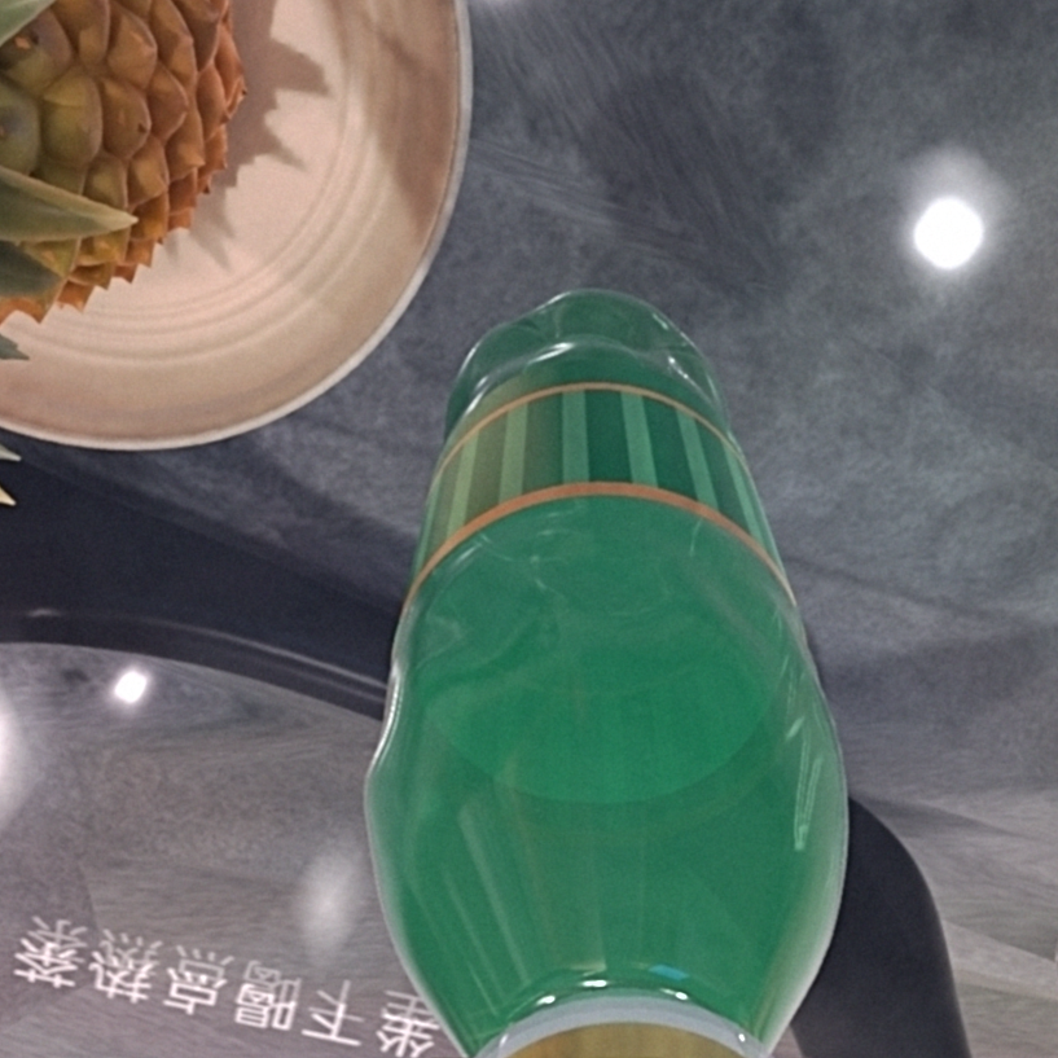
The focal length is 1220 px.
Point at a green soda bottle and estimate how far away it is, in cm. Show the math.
Pixel: (582, 532)
Edge pixels: (364, 789), (846, 789)
Span in the image = 846 - 364 = 482 px
Actual span: about 5.8 cm
Distance = focal length * actual span / span in the image = 1220 * 5.8 / 482 = 14.7 cm
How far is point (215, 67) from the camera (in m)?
0.269
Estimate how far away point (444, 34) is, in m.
0.293
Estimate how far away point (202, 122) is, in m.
0.261
